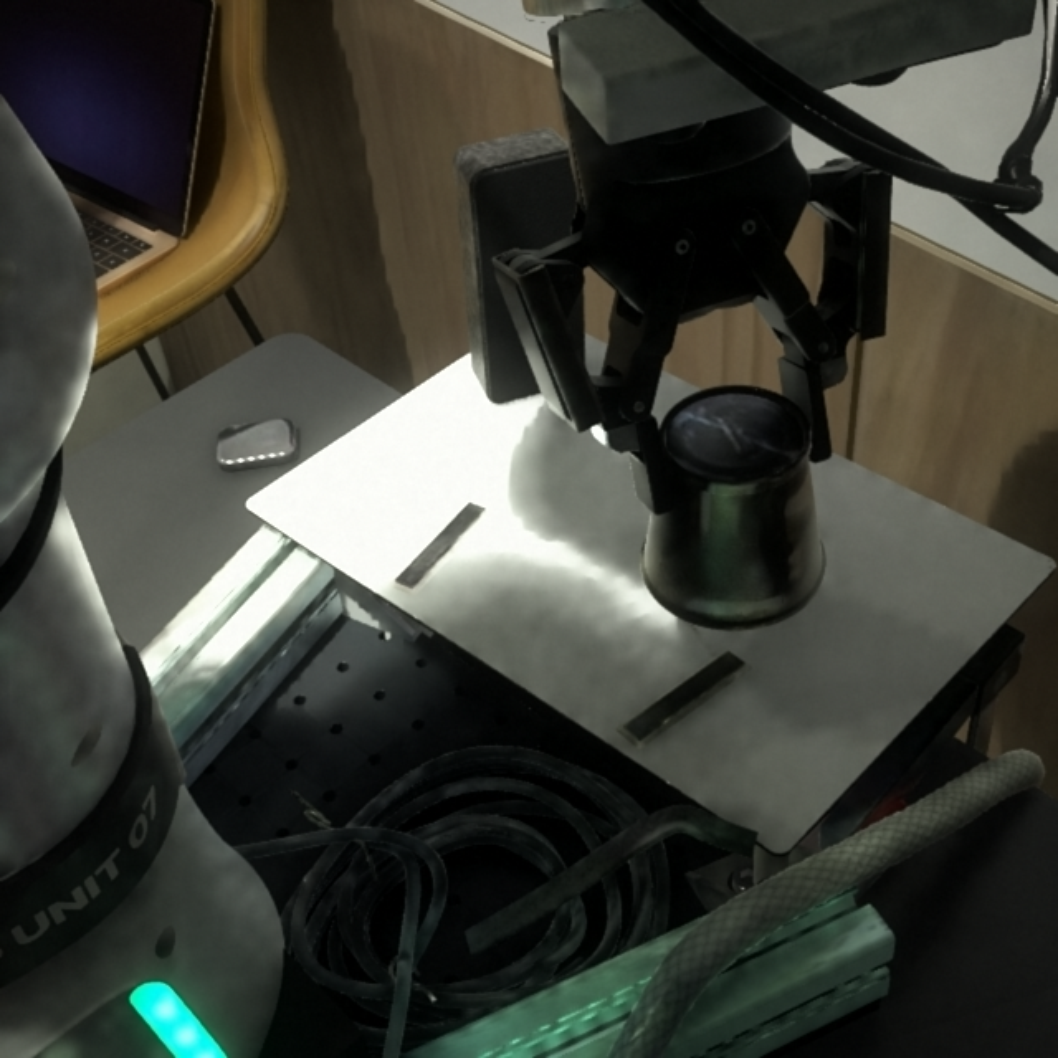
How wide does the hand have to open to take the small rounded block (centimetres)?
4.2 cm
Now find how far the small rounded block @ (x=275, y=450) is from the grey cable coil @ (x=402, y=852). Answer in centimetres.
29.9 cm
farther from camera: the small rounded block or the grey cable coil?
The small rounded block
